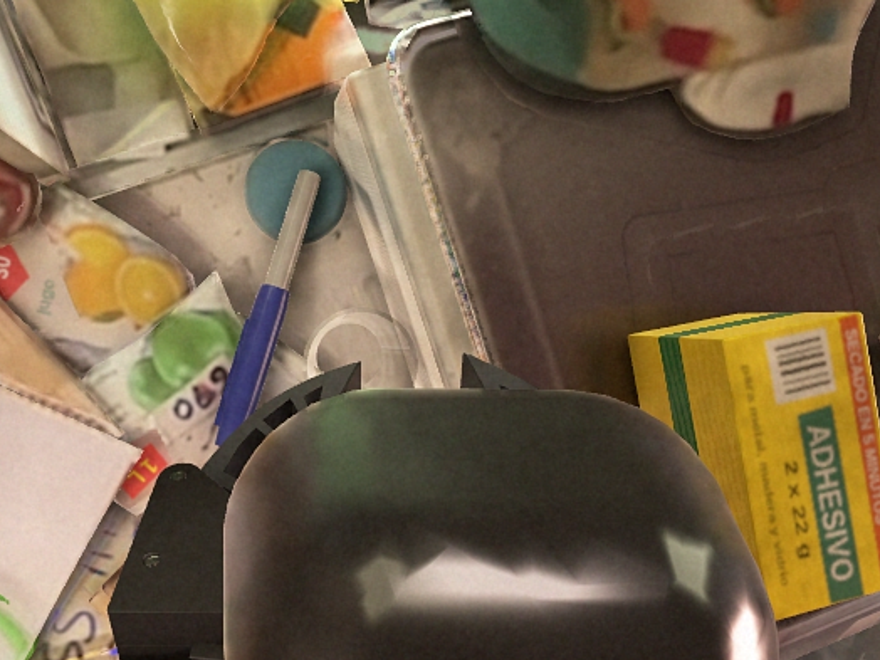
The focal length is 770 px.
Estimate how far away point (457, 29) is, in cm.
24.9
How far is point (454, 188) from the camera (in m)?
0.250
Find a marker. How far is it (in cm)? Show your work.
Pixel: (301, 207)
Opposite edges: (276, 287), (310, 171)
Size in the image = sqrt((310 - 276)^2 + (287 - 171)^2) = 121 px
Actual size ≈ 5.5 cm
Distance from the camera = focal length * actual size / size in the image = 770 * 5.5 / 121 = 35.0 cm
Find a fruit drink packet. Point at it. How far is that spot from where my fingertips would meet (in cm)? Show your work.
Where the fingertips would meet: at (409, 379), depth ≈ 19.3 cm
Fruit drink packet: at (81, 259), depth ≈ 31.6 cm
Forward = object depth - fingertip depth = 31.6 - 19.3 = 12.3 cm
Right of the fingertips ≈ -12.9 cm
Down from the fingertips ≈ -4.2 cm
Distance = sqrt(forward^2 + right^2 + down^2) = sqrt(12.3^2 + (-12.9)^2 + (-4.2)^2) = 18.3 cm
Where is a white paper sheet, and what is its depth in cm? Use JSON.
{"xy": [10, 534], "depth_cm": 32.6}
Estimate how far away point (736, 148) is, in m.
0.263
